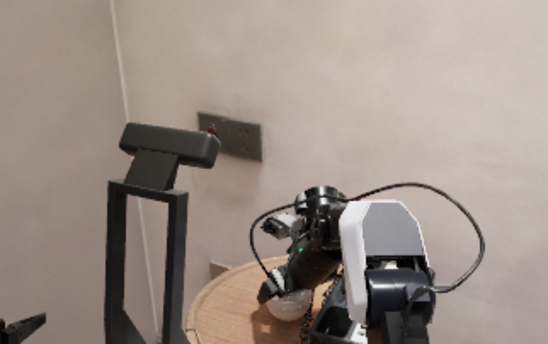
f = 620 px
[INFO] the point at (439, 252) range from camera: 122 cm.
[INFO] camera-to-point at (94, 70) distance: 143 cm.
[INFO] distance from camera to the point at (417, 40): 109 cm.
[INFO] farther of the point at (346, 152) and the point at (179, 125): The point at (179, 125).
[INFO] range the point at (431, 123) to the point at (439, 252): 26 cm.
